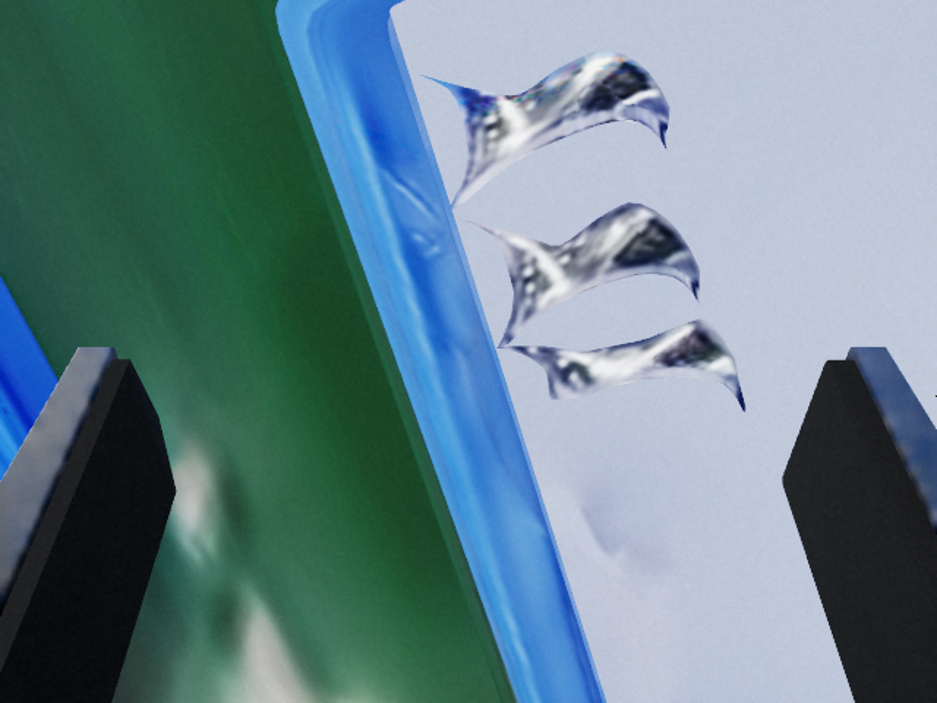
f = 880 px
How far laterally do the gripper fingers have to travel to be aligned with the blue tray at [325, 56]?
6.4 cm left

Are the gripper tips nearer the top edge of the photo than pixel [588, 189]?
No

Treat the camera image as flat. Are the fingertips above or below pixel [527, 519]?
Above

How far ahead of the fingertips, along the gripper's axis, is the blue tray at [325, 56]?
29.6 cm

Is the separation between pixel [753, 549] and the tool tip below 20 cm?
No

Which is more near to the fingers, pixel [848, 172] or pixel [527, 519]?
Pixel [848, 172]

